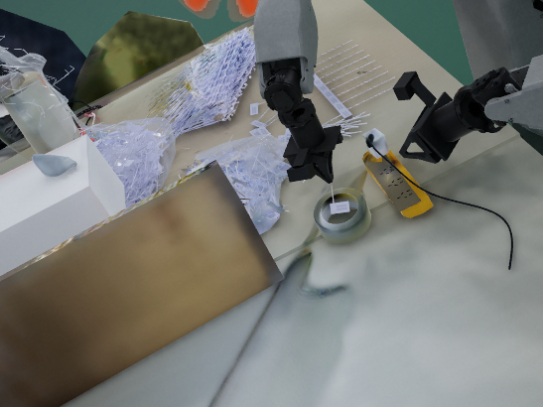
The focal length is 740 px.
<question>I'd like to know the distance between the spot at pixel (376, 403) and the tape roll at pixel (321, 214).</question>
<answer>roughly 0.42 m</answer>
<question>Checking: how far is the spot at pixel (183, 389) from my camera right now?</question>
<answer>roughly 1.29 m</answer>
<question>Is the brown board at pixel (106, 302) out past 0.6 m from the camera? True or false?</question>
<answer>true</answer>
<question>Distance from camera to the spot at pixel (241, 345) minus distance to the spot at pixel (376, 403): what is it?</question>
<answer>roughly 0.20 m</answer>
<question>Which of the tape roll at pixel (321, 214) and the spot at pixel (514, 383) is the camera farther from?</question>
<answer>the tape roll at pixel (321, 214)</answer>
